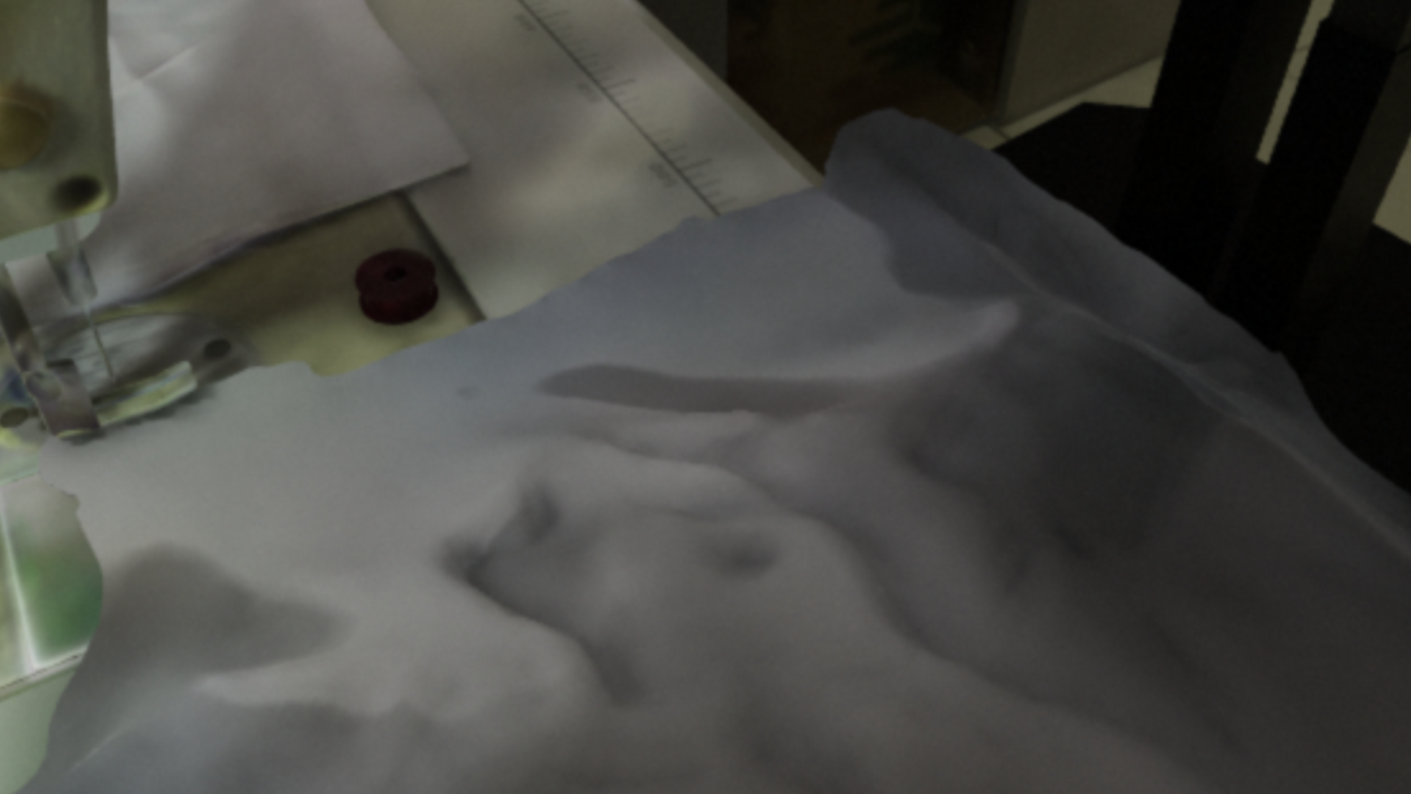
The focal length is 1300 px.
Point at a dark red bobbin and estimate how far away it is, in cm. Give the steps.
Pixel: (405, 277)
Edges: (391, 248), (400, 325)
Apparent span = √((400 − 391)² + (325 − 248)²) = 78 px
Actual span ≈ 2.2 cm
Distance = focal length × actual span ÷ apparent span = 1300 × 2.2 ÷ 78 = 36.7 cm
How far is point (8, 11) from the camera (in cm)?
22.3
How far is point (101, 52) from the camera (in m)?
0.236
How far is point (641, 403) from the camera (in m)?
0.315
